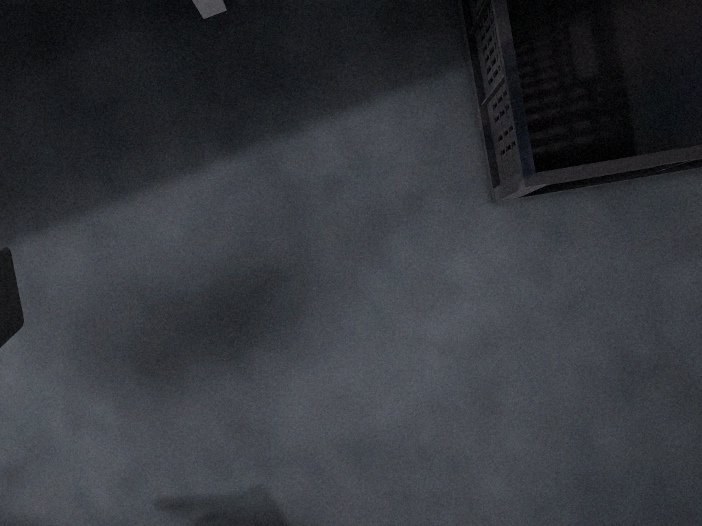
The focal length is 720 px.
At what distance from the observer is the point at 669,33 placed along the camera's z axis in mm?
1084

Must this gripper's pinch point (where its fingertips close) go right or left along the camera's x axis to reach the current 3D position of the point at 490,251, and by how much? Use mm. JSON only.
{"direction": "right", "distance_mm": 211}

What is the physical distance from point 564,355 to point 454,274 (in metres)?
0.21

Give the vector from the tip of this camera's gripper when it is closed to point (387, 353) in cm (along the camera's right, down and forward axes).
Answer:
(5.4, 13.5, 100.2)

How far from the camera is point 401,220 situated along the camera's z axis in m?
1.10

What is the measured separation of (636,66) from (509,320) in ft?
1.41

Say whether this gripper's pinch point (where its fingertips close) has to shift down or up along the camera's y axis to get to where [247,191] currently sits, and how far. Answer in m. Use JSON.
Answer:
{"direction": "up", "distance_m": 0.112}

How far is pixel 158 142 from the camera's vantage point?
1104mm

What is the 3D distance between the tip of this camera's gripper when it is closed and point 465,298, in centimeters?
101.7

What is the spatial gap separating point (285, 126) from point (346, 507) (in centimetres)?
59.0

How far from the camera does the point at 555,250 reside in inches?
43.14

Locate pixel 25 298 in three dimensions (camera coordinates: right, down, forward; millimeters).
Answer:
(-500, 55, 1105)

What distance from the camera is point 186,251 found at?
110.2 centimetres

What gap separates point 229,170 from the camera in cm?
110.2

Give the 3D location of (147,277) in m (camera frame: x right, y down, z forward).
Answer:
(-0.312, 0.023, 1.103)

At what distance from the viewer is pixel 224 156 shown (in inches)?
43.41

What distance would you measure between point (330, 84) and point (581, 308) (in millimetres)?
512

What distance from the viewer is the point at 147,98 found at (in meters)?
1.10

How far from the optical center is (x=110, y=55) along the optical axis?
1106 millimetres

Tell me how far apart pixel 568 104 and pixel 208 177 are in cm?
55.7

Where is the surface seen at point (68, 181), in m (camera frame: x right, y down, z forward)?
(-0.433, -0.126, 1.105)

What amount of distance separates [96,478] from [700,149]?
96.6 centimetres
